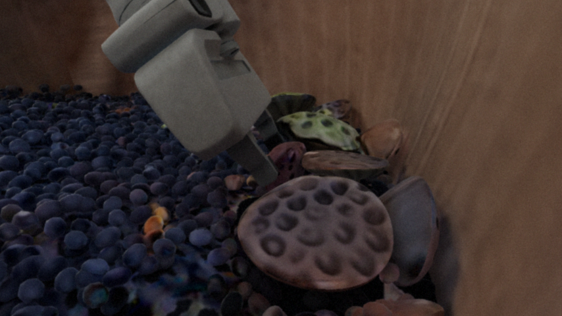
additional distance pixel (273,56) beyond pixel (426,30):
23.3 centimeters
depth at pixel (561,195):
10.0 centimeters
Euclidean distance pixel (509,66) to pixel (177,4):
19.0 centimeters
range offset pixel (189,204) behind pixel (509,66):
6.3 centimeters
Euclidean distance pixel (273,56) to pixel (426,30):
28.8 centimeters
camera depth of pixel (177,4):
18.0 centimeters
